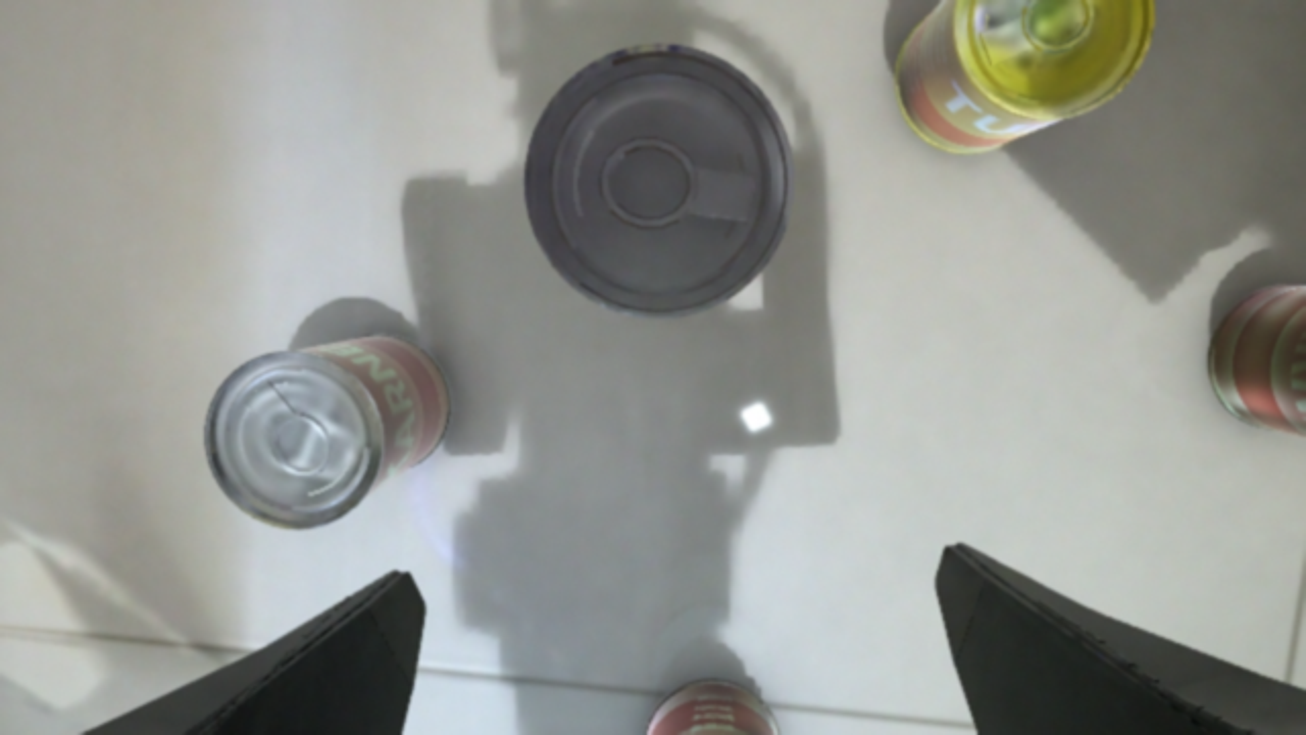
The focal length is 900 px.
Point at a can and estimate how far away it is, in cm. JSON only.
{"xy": [666, 235], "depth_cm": 18.3}
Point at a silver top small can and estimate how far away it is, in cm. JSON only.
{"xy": [358, 419], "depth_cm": 26.8}
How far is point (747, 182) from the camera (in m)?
0.18
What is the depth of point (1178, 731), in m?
0.08
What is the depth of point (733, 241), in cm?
18.1
